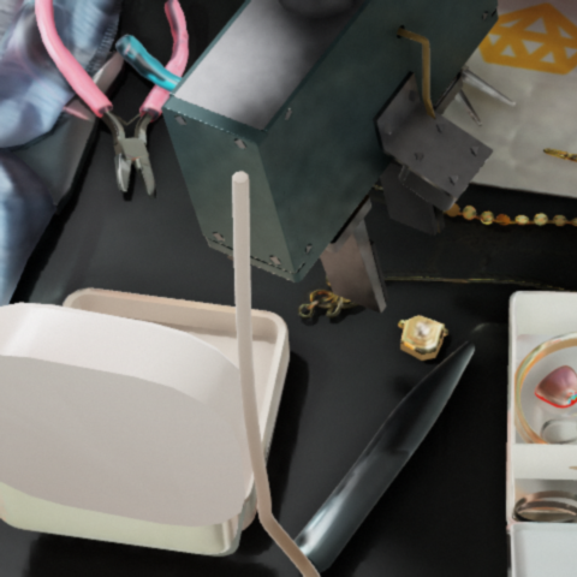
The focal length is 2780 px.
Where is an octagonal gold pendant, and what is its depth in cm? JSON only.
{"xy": [418, 345], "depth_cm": 119.5}
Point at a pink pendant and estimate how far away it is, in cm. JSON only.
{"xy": [567, 387], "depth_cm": 118.0}
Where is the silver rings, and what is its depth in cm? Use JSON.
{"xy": [552, 515], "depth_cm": 114.8}
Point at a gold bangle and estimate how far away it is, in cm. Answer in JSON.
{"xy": [528, 436], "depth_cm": 116.1}
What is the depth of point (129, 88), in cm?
127.3
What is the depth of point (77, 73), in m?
1.249
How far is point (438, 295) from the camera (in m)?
1.217
